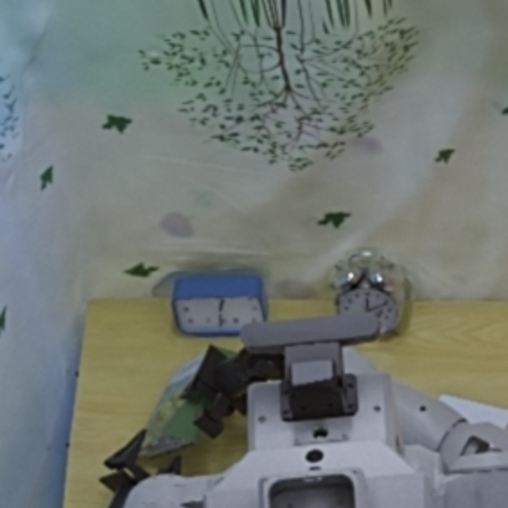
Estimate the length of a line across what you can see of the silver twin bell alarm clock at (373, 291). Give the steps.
Actual size ≈ 11.7 cm
Opposite edges: (330, 284), (403, 297)
Apparent size = √((403 - 330)² + (297 - 284)²) = 74 px
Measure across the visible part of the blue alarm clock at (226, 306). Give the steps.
Actual size ≈ 15.5 cm
Opposite edges: (170, 306), (269, 306)
Apparent size = 269 - 170 = 99 px
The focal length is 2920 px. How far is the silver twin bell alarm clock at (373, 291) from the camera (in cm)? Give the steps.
Depth = focal length · actual size / apparent size = 2920 · 11.7 / 74 = 461.7 cm
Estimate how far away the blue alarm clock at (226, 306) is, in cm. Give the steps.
Depth = focal length · actual size / apparent size = 2920 · 15.5 / 99 = 457.2 cm
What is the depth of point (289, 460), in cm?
358.9
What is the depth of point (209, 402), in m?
4.459
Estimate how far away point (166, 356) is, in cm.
465.2
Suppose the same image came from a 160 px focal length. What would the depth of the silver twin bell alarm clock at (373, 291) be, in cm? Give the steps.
Depth = focal length · actual size / apparent size = 160 · 11.7 / 74 = 25.3 cm
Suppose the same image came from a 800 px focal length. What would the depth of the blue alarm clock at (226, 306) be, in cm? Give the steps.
Depth = focal length · actual size / apparent size = 800 · 15.5 / 99 = 125.3 cm
